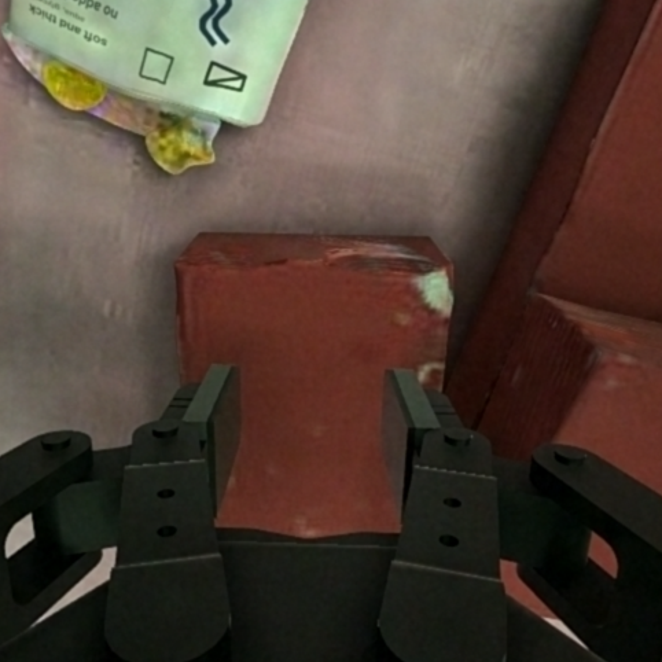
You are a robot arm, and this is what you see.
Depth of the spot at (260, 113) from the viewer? 252 mm
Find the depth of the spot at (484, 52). 271 mm
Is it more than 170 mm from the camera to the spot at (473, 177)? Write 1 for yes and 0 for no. 1
